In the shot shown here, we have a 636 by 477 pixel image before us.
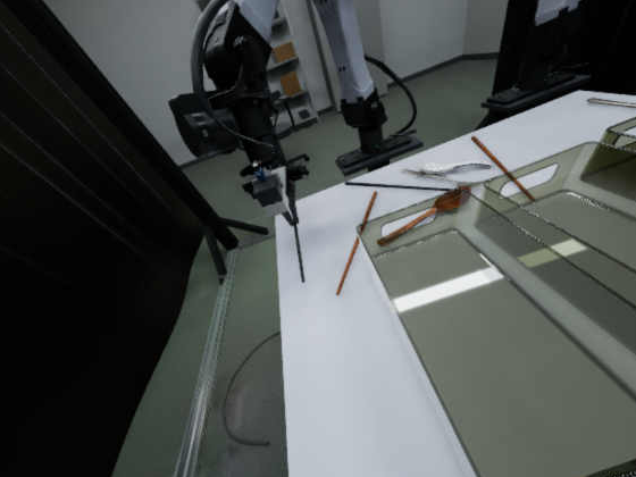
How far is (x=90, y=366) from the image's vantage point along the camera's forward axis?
864 millimetres

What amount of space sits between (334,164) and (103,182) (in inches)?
66.57

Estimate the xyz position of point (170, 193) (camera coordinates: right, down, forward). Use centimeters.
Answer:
(-117.2, -36.3, 173.5)

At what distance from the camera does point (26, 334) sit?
2.423 ft

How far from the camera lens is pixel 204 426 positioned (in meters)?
0.81

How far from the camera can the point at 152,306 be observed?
1.15m

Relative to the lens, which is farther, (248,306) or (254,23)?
(248,306)

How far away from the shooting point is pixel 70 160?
111.8cm

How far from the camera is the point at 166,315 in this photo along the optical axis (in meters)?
1.20

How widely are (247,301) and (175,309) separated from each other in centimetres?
43.9

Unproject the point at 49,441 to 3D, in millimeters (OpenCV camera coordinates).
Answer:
(-855, 645, 721)

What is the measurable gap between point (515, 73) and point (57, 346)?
8.004 feet

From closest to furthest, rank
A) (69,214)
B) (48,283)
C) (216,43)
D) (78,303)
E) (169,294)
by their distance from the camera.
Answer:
(216,43), (48,283), (78,303), (69,214), (169,294)

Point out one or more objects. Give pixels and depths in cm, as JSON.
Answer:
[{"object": "white soup spoon", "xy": [436, 168], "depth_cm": 44.0}, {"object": "see-through plastic bin", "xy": [469, 306], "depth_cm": 24.1}]

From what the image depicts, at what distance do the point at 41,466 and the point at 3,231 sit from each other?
76.6cm

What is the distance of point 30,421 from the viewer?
2.335ft

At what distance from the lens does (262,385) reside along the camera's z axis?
0.86 meters

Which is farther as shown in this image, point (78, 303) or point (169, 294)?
point (169, 294)
